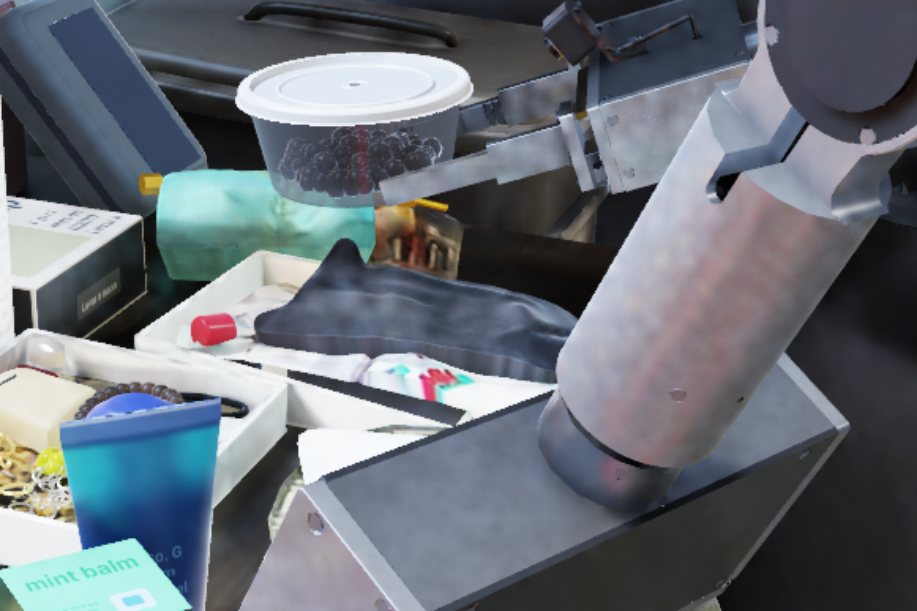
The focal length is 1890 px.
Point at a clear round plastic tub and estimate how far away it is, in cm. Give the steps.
Location: (346, 136)
Edges: (255, 130), (456, 130)
Size in pixels = 456 − 255 = 201 px
True size ≈ 9.7 cm
Depth = focal length × true size ÷ size in pixels = 1890 × 9.7 ÷ 201 = 91.2 cm
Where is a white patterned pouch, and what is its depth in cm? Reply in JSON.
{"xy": [447, 389], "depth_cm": 85.4}
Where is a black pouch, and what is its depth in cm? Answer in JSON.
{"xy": [336, 291], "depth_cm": 92.1}
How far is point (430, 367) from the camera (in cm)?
86.3
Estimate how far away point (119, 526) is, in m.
0.626
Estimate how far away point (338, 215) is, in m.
1.020
